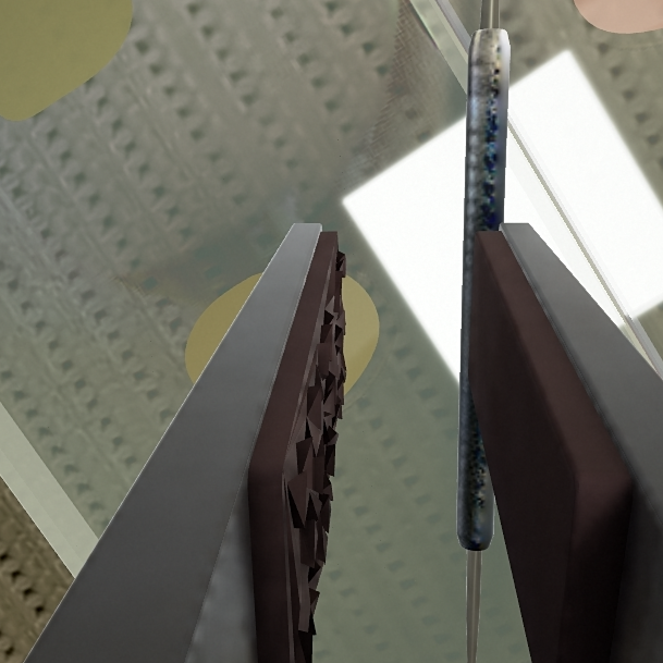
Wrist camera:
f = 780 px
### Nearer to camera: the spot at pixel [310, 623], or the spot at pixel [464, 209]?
The spot at pixel [310, 623]

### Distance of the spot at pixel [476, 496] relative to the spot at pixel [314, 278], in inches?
Approx. 2 inches

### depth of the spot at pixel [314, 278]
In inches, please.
Approx. 3 inches

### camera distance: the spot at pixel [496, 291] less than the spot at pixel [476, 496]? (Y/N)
Y

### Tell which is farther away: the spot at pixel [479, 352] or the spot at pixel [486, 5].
The spot at pixel [486, 5]

